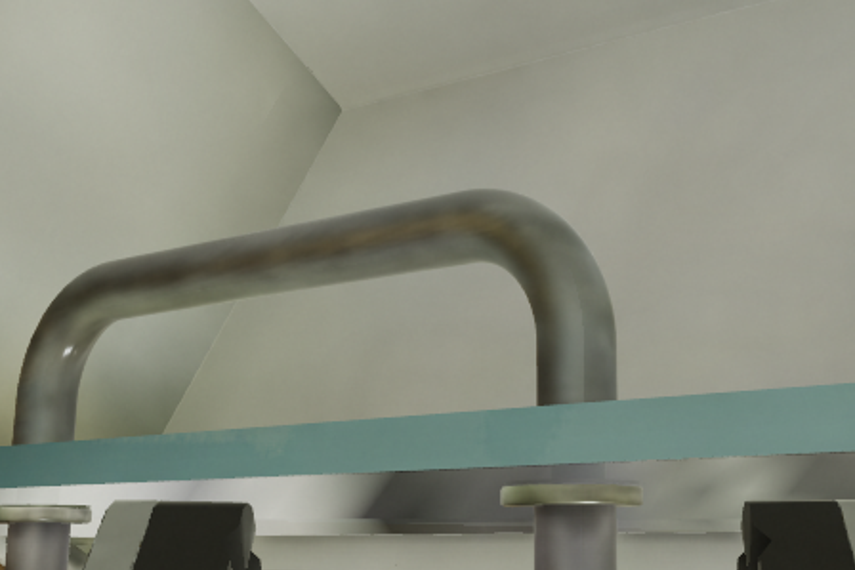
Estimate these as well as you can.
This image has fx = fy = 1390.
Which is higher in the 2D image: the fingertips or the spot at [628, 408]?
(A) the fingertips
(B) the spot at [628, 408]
B
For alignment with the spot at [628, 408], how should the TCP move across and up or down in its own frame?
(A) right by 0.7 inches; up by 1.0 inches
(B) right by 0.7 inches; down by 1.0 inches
B
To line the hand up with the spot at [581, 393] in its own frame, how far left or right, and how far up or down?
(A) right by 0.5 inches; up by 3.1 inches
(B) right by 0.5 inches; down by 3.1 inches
B
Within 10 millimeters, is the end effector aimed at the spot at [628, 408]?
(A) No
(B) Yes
A
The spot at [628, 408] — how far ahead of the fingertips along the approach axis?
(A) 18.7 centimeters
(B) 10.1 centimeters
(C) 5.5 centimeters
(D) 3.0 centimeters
C
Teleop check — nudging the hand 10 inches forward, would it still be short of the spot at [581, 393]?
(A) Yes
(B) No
B
